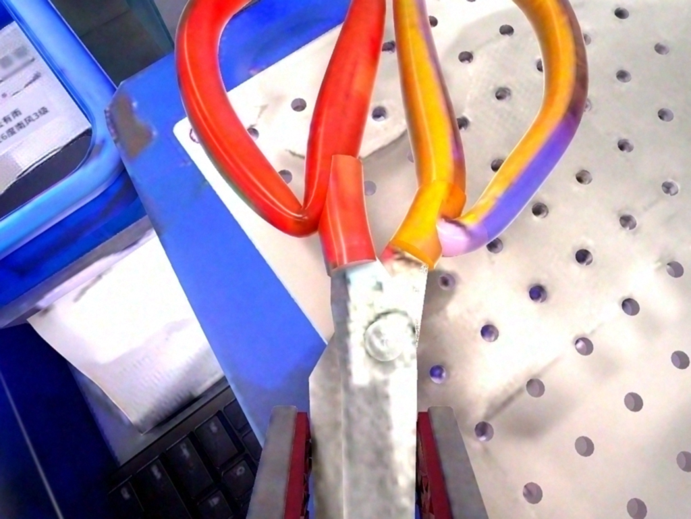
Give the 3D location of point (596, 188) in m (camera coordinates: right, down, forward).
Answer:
(0.100, -0.028, 0.184)

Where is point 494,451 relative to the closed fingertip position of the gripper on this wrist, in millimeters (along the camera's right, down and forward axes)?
(47, 25, 54)

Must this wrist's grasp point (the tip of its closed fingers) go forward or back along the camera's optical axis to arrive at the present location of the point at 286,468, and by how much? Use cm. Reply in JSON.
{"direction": "back", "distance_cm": 1.8}

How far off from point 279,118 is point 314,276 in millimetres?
70

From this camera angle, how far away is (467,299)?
0.563 feet

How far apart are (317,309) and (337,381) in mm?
70

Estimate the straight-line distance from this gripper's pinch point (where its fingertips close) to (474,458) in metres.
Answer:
0.072

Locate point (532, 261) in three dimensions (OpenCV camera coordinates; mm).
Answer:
(71, 1, 176)

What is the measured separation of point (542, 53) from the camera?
0.128m

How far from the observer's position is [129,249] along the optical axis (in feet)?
0.913

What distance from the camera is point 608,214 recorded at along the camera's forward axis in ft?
0.595

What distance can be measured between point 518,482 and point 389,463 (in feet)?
0.273

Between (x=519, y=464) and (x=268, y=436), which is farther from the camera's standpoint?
(x=519, y=464)

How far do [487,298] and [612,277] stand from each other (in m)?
0.048

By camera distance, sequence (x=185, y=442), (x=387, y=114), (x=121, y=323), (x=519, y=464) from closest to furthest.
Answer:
(x=519, y=464) → (x=387, y=114) → (x=185, y=442) → (x=121, y=323)

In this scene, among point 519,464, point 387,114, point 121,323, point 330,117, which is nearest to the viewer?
point 330,117

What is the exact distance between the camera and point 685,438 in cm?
15.8

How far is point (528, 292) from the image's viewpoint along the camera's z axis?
0.565ft

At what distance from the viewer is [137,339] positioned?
26.7cm

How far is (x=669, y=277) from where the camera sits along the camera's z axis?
6.85 inches

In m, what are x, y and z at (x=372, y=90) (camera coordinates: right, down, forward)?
(0.007, -0.045, 0.123)

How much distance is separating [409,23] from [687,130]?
14.3cm

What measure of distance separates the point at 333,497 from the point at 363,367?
2.7cm

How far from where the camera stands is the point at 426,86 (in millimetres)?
117

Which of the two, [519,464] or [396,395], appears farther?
[519,464]

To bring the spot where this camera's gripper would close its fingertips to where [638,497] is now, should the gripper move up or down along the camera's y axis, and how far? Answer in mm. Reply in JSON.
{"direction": "down", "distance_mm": 39}

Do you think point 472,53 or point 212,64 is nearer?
point 212,64
